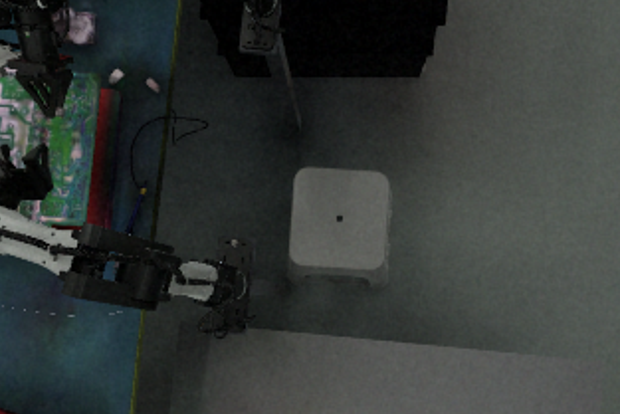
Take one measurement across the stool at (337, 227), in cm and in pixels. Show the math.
Real span ≈ 27.8 cm
Edge pixels: (291, 225), (389, 231)
Apparent span = √((389 - 291)² + (231 - 225)²) = 98 px
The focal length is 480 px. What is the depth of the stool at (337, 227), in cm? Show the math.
Depth = focal length × real span / apparent span = 480 × 27.8 / 98 = 136.2 cm
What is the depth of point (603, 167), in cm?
182.9
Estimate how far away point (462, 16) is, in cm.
185.6
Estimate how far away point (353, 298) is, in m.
1.80
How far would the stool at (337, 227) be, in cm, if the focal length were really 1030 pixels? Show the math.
Depth = focal length × real span / apparent span = 1030 × 27.8 / 98 = 292.2 cm
